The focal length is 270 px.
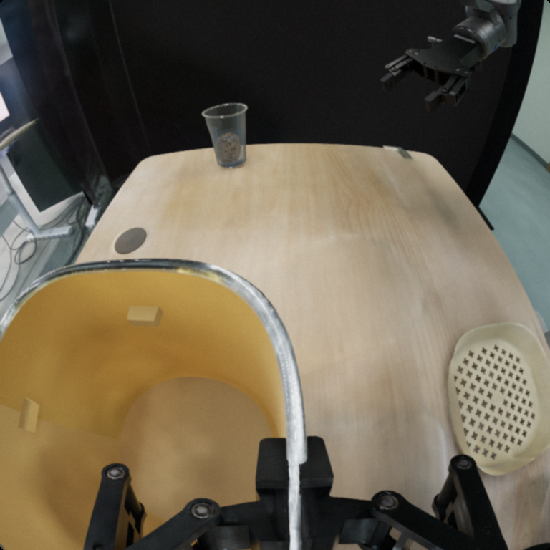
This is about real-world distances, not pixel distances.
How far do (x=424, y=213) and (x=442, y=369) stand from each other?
0.723 ft

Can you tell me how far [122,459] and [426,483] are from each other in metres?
0.235

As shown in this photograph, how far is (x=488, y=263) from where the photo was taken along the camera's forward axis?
267 millimetres

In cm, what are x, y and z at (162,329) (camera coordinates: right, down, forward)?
(-6.1, 3.0, 13.5)

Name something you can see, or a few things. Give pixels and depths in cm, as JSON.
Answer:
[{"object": "cream perforated strainer tray", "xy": [517, 363], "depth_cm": 18.1}, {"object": "clear plastic cup", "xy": [233, 153], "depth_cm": 37.9}]

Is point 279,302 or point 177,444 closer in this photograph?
point 177,444

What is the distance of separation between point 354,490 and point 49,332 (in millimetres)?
221

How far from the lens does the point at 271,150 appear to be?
1.443 ft

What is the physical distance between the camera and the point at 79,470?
0.338 ft

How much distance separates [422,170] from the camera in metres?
0.400

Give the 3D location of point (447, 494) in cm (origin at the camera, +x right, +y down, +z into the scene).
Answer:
(4.5, 5.7, 4.2)

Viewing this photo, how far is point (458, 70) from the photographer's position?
0.180 m

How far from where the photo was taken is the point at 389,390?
19.0 cm

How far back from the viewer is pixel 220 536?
0.036 meters

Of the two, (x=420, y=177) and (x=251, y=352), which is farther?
(x=420, y=177)

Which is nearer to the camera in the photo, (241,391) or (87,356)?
(87,356)

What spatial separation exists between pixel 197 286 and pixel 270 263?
17.9 centimetres

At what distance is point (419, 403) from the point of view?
7.07 inches
